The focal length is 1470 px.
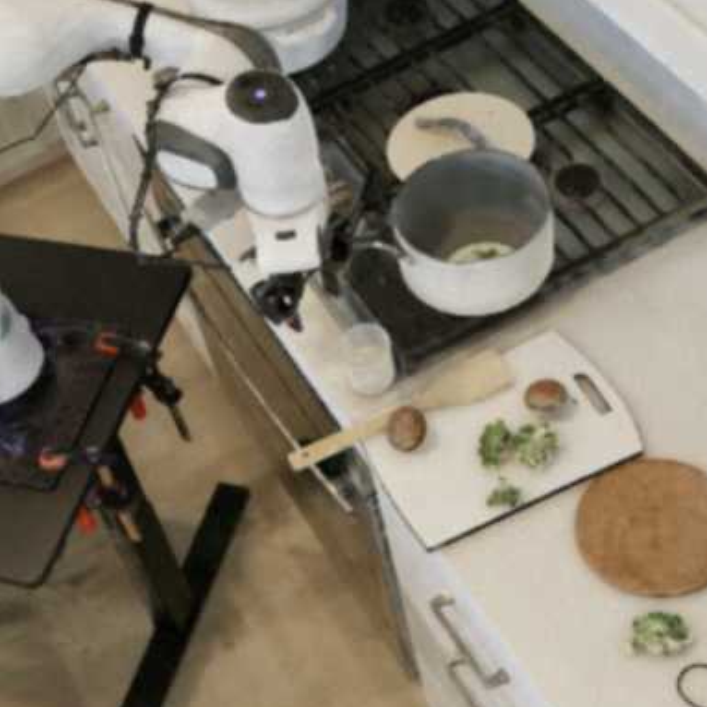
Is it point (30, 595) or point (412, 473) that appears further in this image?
point (30, 595)

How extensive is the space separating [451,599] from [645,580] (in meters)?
0.290

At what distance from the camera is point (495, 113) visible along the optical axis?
2.088 meters

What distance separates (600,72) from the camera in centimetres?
219.2

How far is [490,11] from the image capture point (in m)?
2.244

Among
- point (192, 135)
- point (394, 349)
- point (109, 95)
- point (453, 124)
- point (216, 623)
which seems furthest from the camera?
point (216, 623)

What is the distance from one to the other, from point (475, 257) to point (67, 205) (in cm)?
188.9

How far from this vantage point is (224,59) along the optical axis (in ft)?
4.942

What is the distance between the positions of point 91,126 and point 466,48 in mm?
946

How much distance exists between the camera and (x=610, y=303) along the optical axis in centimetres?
191.7

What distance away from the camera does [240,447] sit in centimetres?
303.7

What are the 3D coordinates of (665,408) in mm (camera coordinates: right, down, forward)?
(377, 68, 1802)

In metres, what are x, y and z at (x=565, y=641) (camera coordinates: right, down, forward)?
(0.235, 0.319, 1.624)

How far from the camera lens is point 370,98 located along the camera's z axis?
2.231 m

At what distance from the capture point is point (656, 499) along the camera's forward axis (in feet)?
5.625

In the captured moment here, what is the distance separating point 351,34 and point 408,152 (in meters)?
0.355

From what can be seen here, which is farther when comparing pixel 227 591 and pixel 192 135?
pixel 227 591

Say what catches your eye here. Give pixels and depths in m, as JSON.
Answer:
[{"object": "broccoli floret", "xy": [654, 621], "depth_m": 1.584}, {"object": "white lidded pot", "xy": [323, 26], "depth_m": 2.118}, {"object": "white saucepan", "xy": [447, 231], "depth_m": 1.969}]
